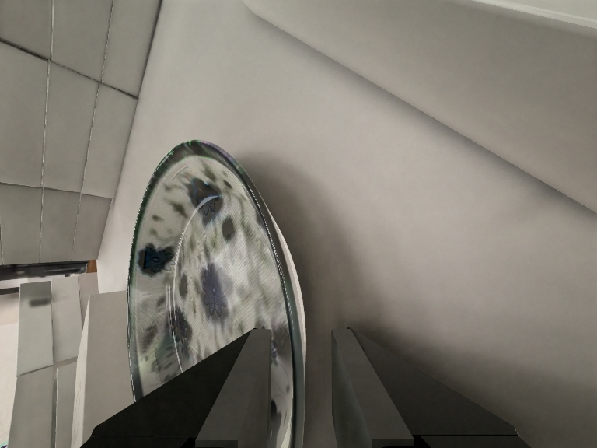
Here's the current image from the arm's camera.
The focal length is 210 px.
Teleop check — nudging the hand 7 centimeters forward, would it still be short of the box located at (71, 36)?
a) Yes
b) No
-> a)
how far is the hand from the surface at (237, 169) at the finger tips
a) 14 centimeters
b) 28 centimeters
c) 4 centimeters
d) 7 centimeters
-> d)
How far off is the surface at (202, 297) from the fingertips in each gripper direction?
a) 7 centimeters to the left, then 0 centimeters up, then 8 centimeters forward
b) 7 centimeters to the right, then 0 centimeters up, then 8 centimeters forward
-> a)
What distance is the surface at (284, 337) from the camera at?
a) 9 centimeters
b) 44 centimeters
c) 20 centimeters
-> a)
